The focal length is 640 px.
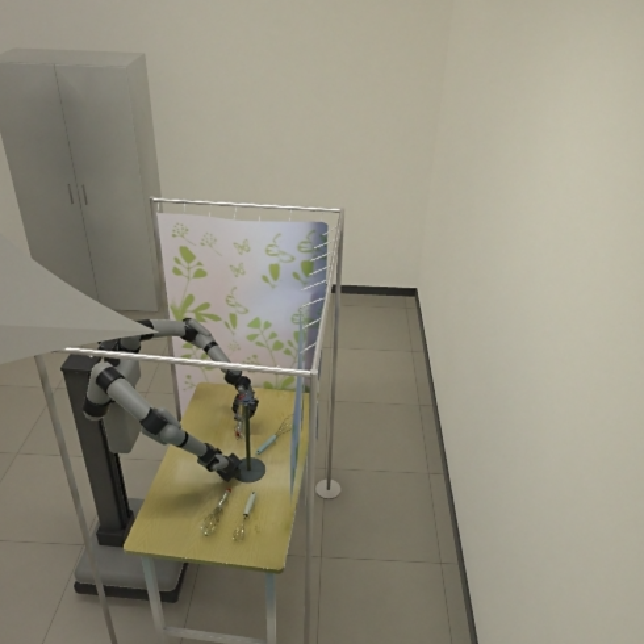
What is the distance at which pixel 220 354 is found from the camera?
106.38 inches

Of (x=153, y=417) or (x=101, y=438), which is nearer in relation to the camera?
(x=153, y=417)

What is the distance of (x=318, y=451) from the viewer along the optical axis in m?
3.828

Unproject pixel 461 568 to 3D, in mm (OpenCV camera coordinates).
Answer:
(680, 1198, 3112)

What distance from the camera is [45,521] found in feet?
10.983

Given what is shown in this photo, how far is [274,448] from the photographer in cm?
280.4

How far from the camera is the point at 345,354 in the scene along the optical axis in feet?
15.276

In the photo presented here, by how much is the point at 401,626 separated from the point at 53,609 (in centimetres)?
159.7

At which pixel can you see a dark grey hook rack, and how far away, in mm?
[251, 467], 2704 mm

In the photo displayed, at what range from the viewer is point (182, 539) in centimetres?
239.6

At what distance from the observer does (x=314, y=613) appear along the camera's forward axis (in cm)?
296.1

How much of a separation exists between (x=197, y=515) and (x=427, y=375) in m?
2.350

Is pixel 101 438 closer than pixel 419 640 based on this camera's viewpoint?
Yes

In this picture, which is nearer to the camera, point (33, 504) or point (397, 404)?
point (33, 504)

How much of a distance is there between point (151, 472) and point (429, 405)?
5.877 ft

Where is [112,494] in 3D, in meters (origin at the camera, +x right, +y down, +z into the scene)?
(-0.929, 0.766, 2.839)

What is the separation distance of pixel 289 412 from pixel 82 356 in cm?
97.5

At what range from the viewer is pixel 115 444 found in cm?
261.6
